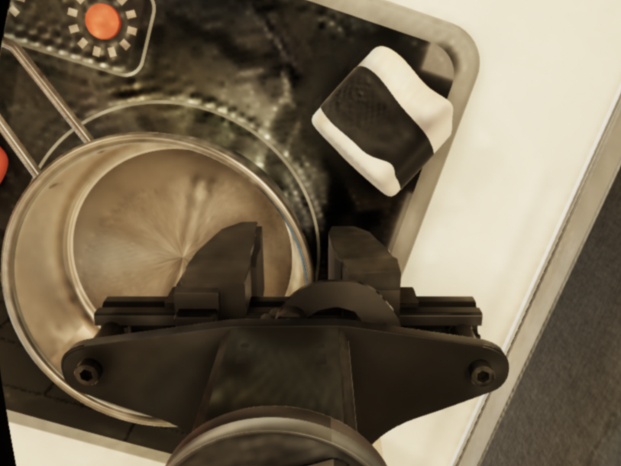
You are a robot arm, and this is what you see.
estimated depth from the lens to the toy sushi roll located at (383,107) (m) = 0.16
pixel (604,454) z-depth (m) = 0.36
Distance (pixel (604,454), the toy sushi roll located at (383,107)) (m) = 0.31
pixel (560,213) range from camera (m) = 0.21
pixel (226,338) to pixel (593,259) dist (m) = 0.37
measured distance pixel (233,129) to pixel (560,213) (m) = 0.12
